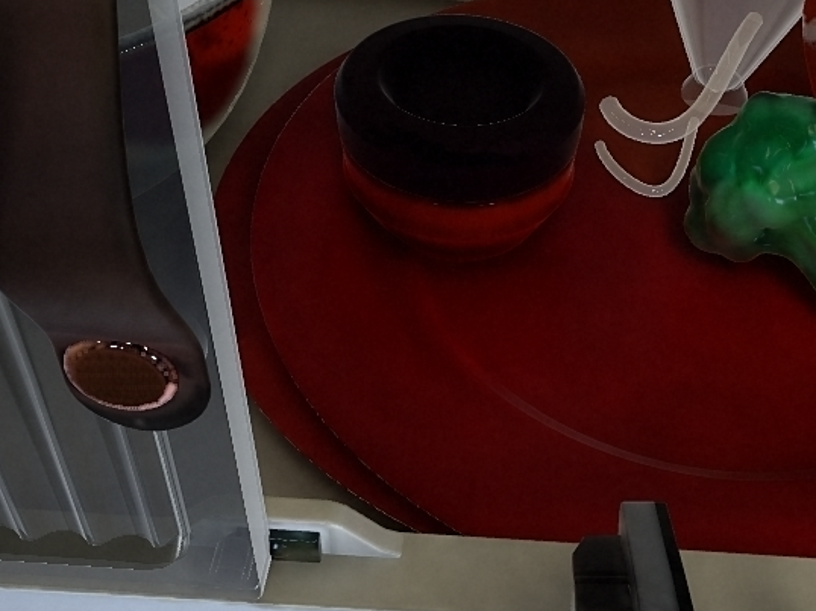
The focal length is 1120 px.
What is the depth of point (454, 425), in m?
0.262
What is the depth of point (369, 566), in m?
0.209
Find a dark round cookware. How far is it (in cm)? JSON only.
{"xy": [440, 102], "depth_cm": 29.9}
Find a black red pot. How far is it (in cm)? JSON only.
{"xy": [496, 231], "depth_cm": 29.7}
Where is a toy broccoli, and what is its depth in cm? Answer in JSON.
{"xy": [759, 170], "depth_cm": 28.8}
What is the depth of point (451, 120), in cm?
29.3
